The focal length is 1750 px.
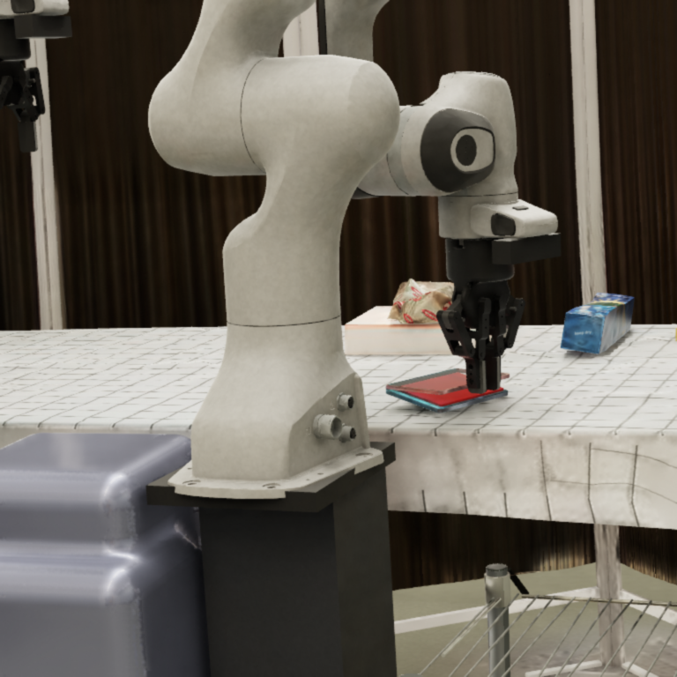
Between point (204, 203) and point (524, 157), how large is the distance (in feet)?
1.806

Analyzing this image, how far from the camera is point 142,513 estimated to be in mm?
1628

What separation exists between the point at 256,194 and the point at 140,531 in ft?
4.433

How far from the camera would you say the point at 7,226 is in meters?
2.948

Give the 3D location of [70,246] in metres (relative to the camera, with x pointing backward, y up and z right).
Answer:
(-3.040, 0.160, -0.465)

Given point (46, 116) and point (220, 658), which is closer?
point (220, 658)

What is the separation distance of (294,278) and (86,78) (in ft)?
4.671

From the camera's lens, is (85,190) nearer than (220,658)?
No

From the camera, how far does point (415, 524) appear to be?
3041 millimetres

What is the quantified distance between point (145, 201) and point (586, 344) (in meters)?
1.003

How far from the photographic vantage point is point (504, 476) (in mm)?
1838

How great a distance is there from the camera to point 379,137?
1594 mm

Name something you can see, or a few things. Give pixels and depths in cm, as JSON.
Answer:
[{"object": "blue box", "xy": [606, 323], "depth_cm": 225.5}]

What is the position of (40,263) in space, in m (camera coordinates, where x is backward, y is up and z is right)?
(-3.042, 0.131, -0.516)

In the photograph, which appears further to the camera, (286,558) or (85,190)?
(85,190)

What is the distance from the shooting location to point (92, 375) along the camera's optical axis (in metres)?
2.328

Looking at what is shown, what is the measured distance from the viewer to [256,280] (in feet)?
5.375

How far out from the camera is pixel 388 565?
5.793ft
